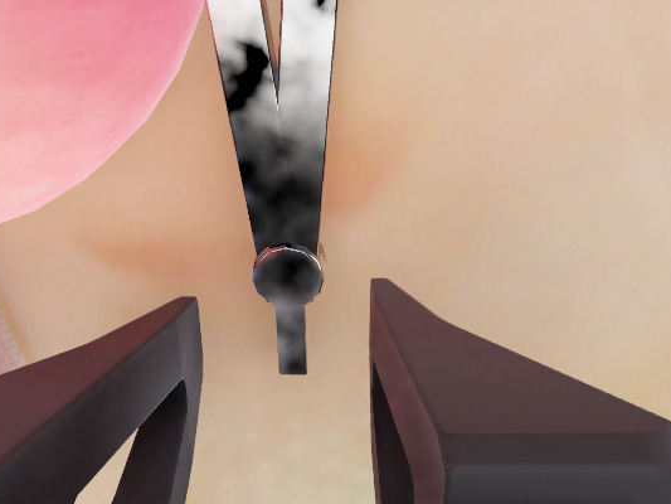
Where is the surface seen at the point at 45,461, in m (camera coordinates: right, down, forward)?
(-0.025, 0.018, 0.078)

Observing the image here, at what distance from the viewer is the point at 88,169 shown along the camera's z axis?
0.315 feet

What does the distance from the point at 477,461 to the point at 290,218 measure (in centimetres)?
8.2

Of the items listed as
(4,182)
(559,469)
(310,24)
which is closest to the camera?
(559,469)

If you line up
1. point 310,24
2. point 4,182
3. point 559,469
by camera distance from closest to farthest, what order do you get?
point 559,469, point 4,182, point 310,24

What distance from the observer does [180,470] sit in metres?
0.13

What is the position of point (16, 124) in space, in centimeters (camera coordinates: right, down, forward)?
(-2.8, -1.1, 7.9)

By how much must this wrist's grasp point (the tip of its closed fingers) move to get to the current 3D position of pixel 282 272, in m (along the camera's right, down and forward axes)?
(0.000, -0.008, 0.001)

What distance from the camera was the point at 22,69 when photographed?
0.07m

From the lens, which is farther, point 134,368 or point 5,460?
point 134,368

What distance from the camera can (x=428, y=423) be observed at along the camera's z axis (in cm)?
7.1

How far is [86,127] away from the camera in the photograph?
0.283ft

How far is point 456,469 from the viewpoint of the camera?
6.3 centimetres

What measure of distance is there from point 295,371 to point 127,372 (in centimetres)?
5.6

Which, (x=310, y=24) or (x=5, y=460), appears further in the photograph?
(x=310, y=24)

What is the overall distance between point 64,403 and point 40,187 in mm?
22

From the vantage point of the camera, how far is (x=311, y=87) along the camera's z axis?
13.0 cm

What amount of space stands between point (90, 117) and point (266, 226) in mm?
58

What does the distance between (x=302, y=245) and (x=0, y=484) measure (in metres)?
0.08

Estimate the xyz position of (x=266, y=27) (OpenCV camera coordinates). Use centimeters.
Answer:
(-1.0, -3.2, 12.7)

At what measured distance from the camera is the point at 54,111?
8.1 centimetres

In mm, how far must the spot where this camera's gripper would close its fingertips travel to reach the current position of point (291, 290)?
6

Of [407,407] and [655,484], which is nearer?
[655,484]

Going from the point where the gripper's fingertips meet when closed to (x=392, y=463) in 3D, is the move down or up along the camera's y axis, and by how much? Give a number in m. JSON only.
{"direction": "down", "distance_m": 0.018}

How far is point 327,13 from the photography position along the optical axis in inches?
4.92

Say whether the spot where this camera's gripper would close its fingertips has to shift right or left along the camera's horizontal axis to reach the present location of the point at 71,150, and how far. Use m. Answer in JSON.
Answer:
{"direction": "left", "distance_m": 0.018}
